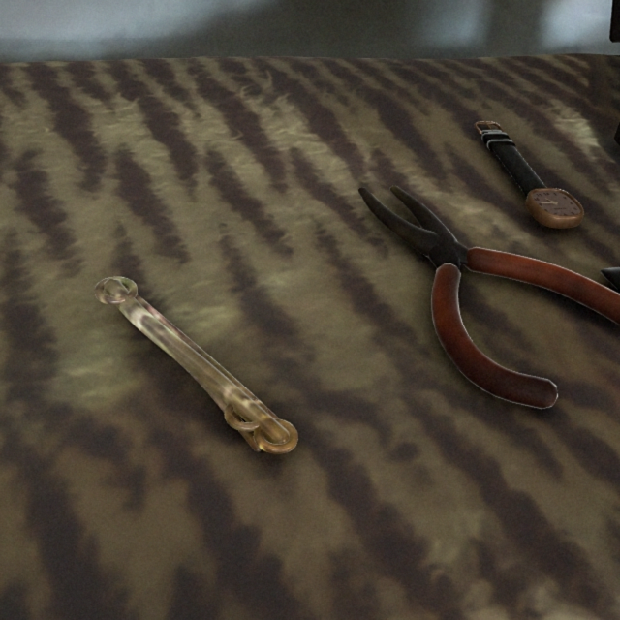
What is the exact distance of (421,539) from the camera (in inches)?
7.02

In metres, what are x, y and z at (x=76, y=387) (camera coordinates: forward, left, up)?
(0.206, 0.066, -0.022)

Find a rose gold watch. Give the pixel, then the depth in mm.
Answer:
(538, 196), 300 mm

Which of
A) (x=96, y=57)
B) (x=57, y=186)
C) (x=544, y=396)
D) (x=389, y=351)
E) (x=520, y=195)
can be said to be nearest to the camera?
(x=544, y=396)

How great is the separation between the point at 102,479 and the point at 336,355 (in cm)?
8.0

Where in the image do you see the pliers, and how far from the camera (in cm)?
[432,228], 27.4 cm

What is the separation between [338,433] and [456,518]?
39 millimetres

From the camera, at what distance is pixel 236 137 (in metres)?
0.33

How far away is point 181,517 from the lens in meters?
0.18

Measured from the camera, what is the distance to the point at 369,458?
0.645 ft

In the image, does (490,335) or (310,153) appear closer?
(490,335)

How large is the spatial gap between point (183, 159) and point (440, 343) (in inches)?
5.49

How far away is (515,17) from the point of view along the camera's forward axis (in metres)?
0.54

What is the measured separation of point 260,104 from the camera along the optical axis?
34.7 cm

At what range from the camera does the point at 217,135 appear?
12.78 inches

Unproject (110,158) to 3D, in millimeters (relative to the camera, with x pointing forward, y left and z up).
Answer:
(300, 81, 62)

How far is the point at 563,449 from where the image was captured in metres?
0.20

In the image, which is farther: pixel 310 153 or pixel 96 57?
pixel 96 57

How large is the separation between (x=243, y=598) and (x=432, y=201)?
0.624 feet
